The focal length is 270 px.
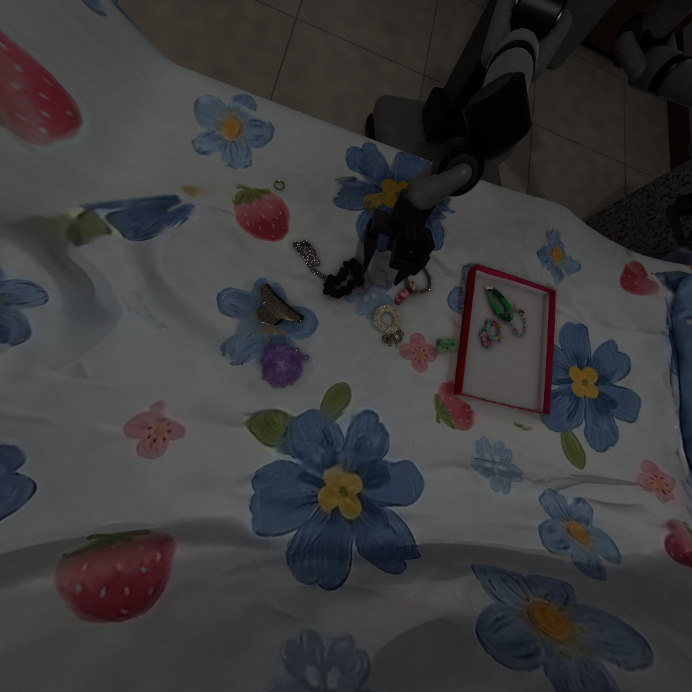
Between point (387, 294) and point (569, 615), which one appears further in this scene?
point (387, 294)

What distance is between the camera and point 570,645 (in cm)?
30.8

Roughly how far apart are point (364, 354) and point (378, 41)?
1.570 metres

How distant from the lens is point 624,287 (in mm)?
692

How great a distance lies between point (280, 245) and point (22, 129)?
394mm

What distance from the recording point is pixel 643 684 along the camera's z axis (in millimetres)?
274

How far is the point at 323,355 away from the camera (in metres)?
0.524

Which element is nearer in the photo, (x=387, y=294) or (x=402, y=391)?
(x=402, y=391)

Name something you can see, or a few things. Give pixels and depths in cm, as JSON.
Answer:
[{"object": "black scrunchie", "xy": [332, 290], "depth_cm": 52.3}, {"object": "white pearl hair tie", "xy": [382, 309], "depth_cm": 55.2}, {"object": "purple hair tie", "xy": [280, 359], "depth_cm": 48.2}, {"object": "red tray", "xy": [513, 365], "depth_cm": 61.4}]

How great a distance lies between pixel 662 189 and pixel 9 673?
1.829m

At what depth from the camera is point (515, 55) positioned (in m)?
0.354

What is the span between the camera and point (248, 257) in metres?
0.524

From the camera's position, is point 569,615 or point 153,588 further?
point 569,615

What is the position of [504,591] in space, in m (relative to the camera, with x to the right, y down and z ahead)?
(0.210, 0.326, 0.362)

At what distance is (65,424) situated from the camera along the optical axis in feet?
1.283

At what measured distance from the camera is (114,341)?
1.461 ft

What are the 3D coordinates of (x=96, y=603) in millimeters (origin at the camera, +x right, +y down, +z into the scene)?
(-256, 264, 280)

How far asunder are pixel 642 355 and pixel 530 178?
1.051 metres
